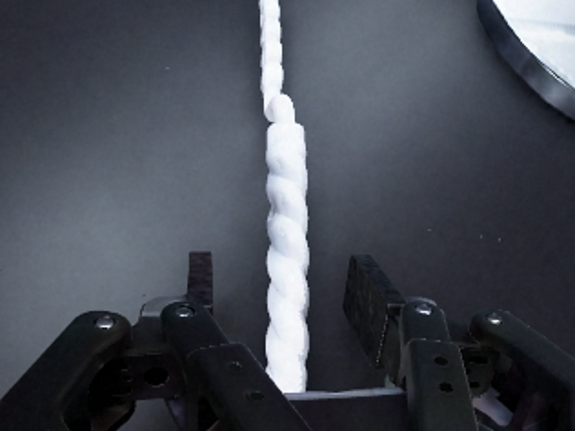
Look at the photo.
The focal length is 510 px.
* **the spot at (472,35) rearward offset from the spot at (321,213):** 0.072 meters
* **camera-nearest of the spot at (71,384) and the spot at (437,239):** the spot at (71,384)
* **3D distance between the spot at (55,420) and the spot at (71,384):** 0.011 meters
* **farther from camera (the spot at (210,360) vs the spot at (153,373)):** the spot at (153,373)
* **estimated depth of the spot at (55,420):** 0.076 meters
